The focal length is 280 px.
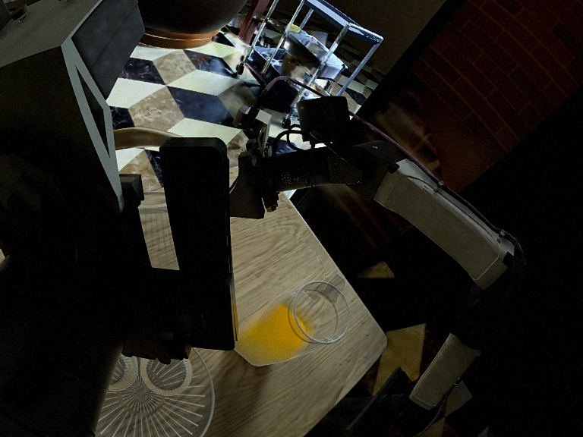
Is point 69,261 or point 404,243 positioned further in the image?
point 404,243

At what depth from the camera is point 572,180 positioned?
82.6cm

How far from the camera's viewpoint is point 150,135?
61.3 centimetres

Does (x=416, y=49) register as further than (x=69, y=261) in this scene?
Yes

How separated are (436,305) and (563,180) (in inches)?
44.68

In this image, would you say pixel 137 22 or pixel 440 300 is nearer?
pixel 137 22

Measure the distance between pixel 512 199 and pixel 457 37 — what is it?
2.828ft

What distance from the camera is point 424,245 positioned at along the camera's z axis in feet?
5.19

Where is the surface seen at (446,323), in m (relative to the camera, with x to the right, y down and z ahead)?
(1.067, 0.722, 1.601)

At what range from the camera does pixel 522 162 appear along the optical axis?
101.2cm

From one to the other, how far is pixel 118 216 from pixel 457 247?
0.32m

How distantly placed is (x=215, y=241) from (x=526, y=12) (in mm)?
1163

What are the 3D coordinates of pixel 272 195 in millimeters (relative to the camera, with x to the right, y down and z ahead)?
(-28, -33, 393)

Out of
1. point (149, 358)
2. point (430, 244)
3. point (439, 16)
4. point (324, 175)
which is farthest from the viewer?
point (430, 244)

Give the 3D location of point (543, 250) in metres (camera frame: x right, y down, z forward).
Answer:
(1.331, 0.171, 1.028)

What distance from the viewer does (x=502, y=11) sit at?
0.57 m

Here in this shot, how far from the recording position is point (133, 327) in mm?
91

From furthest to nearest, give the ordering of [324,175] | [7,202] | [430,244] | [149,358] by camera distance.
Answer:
[430,244], [324,175], [149,358], [7,202]

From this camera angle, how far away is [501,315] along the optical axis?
0.764 ft

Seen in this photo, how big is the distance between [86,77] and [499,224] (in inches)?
64.50

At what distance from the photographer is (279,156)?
0.39 meters

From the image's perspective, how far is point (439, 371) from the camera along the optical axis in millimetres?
337

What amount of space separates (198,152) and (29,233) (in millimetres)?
70
